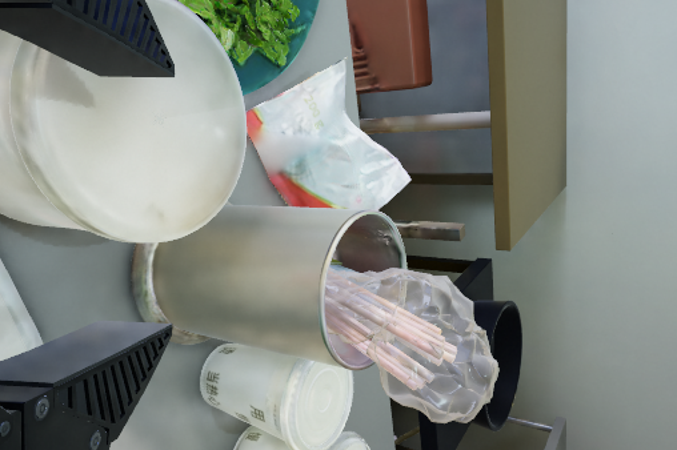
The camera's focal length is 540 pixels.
I need to line up with the pink straws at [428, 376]. How far sideways?
=> right by 10.9 cm
What's the image-vertical offset of the pink straws from the gripper's line in the wrist camera?
=> down by 9.2 cm
Relative to the claw's center line in the wrist camera, how far up or down is the spot at [156, 152]?
=> up by 2.4 cm
Is the spot at [319, 179] at a distance of less than 68 cm from the tips of the gripper fingers?
=> yep
